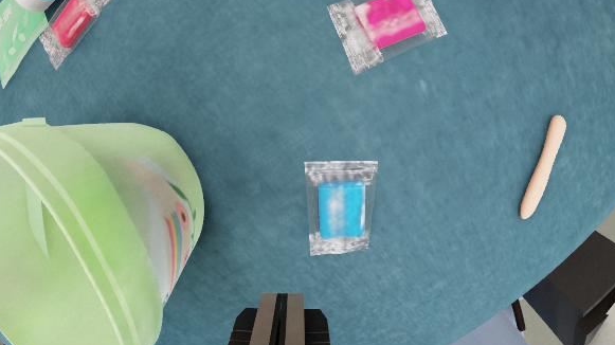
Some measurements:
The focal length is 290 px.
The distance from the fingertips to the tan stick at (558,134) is 9.2 in.
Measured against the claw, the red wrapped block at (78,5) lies left.
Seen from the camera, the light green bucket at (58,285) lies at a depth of 5.8 in.
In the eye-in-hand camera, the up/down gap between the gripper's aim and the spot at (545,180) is 1.1 in up.
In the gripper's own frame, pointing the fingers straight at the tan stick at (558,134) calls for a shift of 8.0 in right and 2.6 in up.
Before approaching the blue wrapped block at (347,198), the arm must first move 1.3 in right and 0.4 in up.
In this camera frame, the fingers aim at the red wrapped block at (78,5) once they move up.
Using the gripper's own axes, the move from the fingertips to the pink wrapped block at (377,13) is 1.9 in right, 4.9 in up and 3.9 in forward.
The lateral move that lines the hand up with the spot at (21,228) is 7.3 in left.
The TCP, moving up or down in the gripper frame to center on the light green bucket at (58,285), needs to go 1.4 in down.
